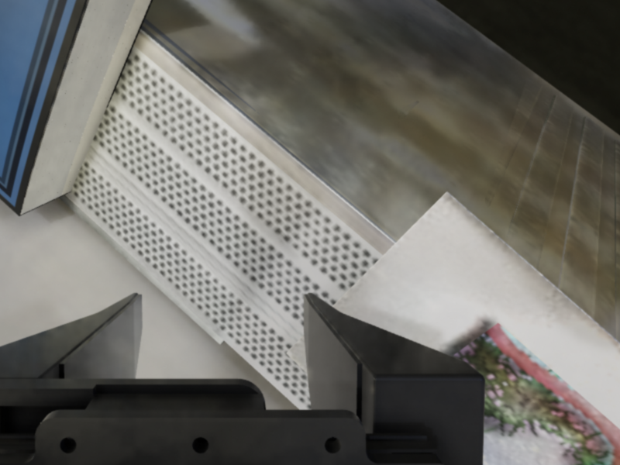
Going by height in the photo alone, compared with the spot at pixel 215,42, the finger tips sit lower.
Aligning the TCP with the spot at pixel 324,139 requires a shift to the right.
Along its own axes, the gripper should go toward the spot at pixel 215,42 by 1 cm to the left and 11 cm up.
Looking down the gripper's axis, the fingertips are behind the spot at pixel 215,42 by 12 cm.
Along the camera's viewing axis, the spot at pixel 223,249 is 30 cm out.
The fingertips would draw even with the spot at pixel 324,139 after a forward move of 10 cm.
